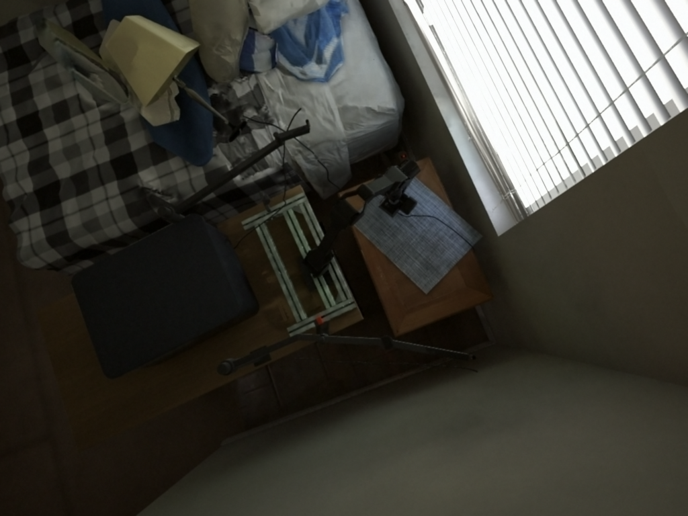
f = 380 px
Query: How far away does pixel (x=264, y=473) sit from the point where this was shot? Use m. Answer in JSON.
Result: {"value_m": 1.25}
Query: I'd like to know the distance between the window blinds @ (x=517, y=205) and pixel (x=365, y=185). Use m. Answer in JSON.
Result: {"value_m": 0.55}
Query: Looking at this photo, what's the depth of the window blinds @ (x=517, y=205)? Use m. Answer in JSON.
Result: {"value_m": 1.29}
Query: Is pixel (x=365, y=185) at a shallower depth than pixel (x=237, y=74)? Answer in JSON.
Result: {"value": true}
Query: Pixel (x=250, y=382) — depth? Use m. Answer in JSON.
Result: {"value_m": 2.17}
